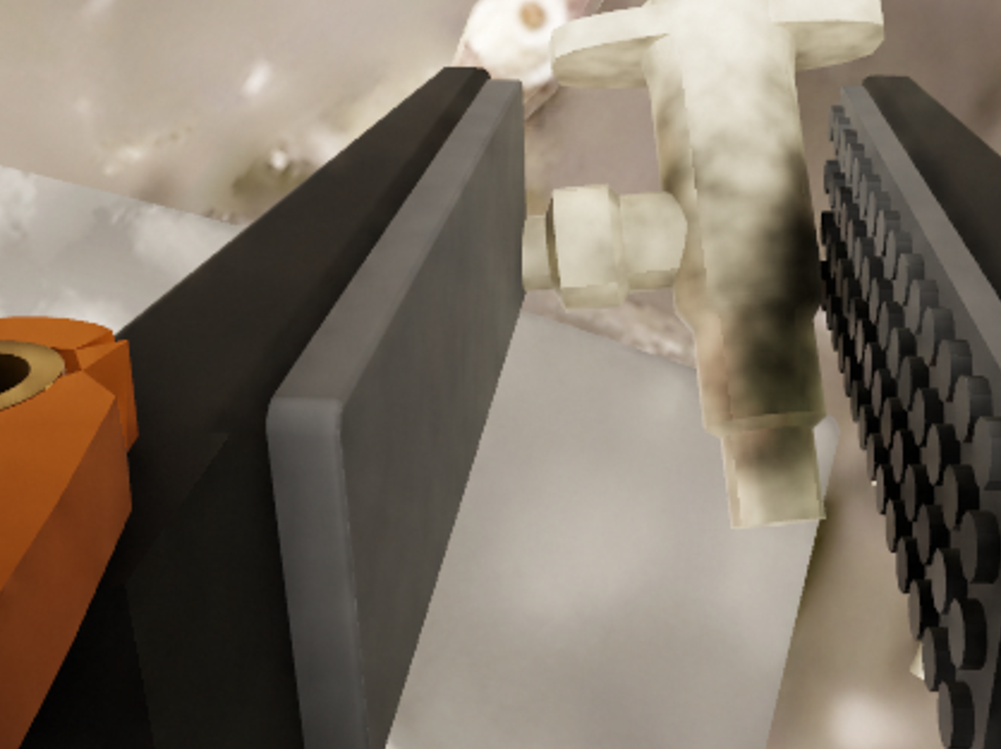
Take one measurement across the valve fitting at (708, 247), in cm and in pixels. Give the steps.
Physical size ≈ 2.7 cm
Endpoints: (525, 225), (821, 261)
Apparent size = sqrt((821 - 525)^2 + (261 - 225)^2) = 298 px
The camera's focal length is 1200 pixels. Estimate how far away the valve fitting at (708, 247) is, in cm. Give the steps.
Depth = focal length * physical size / apparent size = 1200 * 2.7 / 298 = 10.9 cm
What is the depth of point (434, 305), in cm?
6.8
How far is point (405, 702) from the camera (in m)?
0.15
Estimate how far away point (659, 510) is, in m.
0.15
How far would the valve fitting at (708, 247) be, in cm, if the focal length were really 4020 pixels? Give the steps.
Depth = focal length * physical size / apparent size = 4020 * 2.7 / 298 = 36.4 cm
